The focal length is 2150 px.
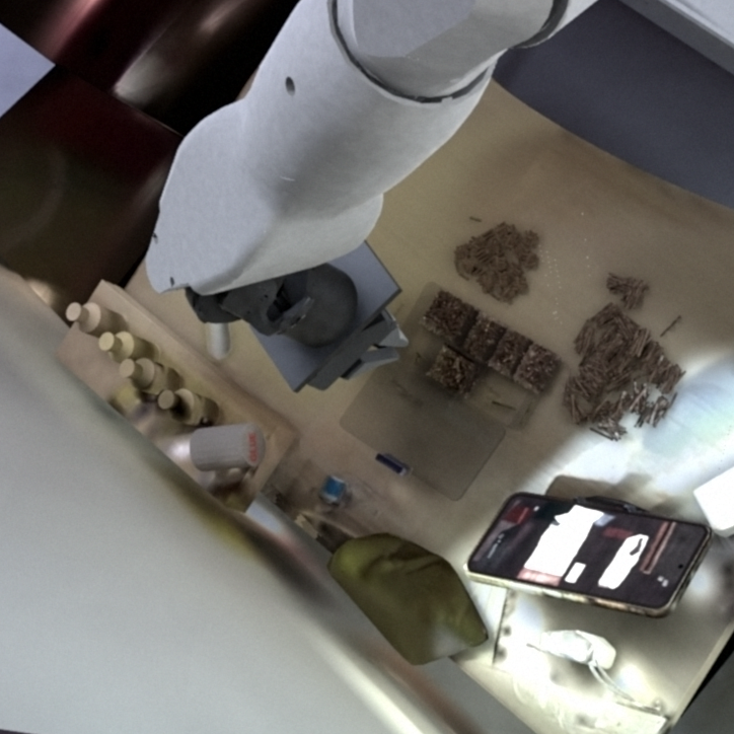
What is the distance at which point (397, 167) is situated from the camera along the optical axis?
1.13 meters

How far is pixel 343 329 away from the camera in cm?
143.7

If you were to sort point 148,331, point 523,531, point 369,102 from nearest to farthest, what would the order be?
point 369,102, point 523,531, point 148,331

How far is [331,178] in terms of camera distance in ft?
3.73

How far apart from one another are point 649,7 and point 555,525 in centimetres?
44.3

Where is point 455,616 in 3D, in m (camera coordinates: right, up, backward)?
(0.061, -0.170, -1.468)

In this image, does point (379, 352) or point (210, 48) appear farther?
point (210, 48)

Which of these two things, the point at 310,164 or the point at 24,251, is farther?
the point at 24,251

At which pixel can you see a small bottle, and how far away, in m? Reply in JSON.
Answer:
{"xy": [193, 404], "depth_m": 1.581}

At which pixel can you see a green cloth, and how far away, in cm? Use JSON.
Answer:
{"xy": [416, 588], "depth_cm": 148.0}

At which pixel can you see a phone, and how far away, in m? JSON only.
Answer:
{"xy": [632, 547], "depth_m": 1.387}

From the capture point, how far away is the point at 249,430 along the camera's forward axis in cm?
156.2

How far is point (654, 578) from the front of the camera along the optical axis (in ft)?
4.46

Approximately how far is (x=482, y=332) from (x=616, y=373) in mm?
113

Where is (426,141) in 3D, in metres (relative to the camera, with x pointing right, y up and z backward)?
(0.030, 0.116, -1.100)

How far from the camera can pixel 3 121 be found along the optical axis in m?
1.93

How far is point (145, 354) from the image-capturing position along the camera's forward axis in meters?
1.64

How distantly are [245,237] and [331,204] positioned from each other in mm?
67

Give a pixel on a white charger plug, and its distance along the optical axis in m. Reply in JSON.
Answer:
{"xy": [731, 491], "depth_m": 1.385}

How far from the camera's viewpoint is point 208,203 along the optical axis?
124.3cm

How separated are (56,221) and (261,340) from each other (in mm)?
448
